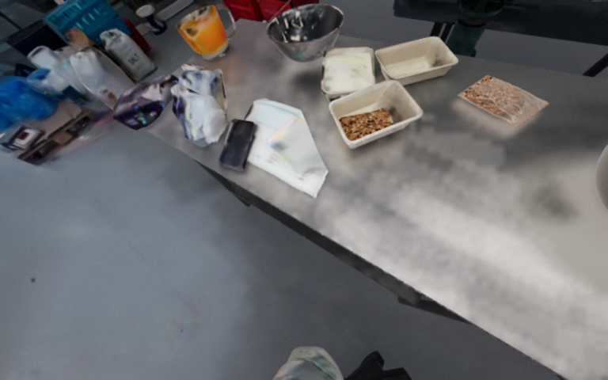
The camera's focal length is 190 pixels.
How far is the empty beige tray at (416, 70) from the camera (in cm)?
47.4
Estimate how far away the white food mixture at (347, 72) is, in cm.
46.9
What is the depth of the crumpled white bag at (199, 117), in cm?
49.2
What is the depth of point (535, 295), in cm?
27.9
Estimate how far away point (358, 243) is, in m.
0.346
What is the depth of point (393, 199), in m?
0.372
